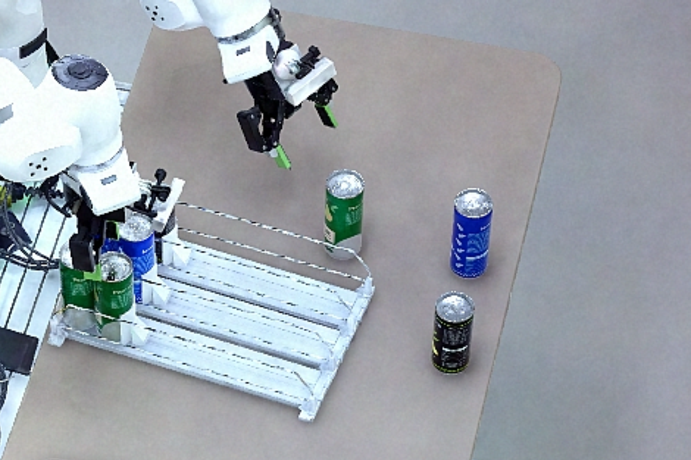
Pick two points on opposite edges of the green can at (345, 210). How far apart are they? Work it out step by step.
Actual span ≈ 5.2 cm
Opposite edges: (325, 209), (362, 211)
Span in the image = √((362 − 325)² + (211 − 209)²) = 37 px
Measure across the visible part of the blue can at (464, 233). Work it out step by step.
Actual span ≈ 5.1 cm
Opposite edges: (451, 232), (489, 235)
Span in the image = √((489 − 451)² + (235 − 232)²) = 38 px
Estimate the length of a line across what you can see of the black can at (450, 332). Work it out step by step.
Actual span ≈ 5.1 cm
Opposite edges: (433, 331), (471, 334)
Span in the image = √((471 − 433)² + (334 − 331)²) = 38 px
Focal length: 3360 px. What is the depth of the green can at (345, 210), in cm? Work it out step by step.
Depth = focal length × actual span / span in the image = 3360 × 5.2 / 37 = 472.2 cm
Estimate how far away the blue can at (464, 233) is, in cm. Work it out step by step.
Depth = focal length × actual span / span in the image = 3360 × 5.1 / 38 = 450.9 cm
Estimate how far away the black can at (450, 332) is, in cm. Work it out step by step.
Depth = focal length × actual span / span in the image = 3360 × 5.1 / 38 = 450.9 cm
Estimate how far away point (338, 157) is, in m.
4.771
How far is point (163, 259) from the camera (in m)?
4.615
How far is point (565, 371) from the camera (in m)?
5.691
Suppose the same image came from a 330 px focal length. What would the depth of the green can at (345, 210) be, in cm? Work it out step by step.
Depth = focal length × actual span / span in the image = 330 × 5.2 / 37 = 46.4 cm
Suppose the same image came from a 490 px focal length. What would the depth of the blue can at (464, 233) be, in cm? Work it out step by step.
Depth = focal length × actual span / span in the image = 490 × 5.1 / 38 = 65.8 cm
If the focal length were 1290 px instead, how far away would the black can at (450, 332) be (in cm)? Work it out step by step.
Depth = focal length × actual span / span in the image = 1290 × 5.1 / 38 = 173.1 cm
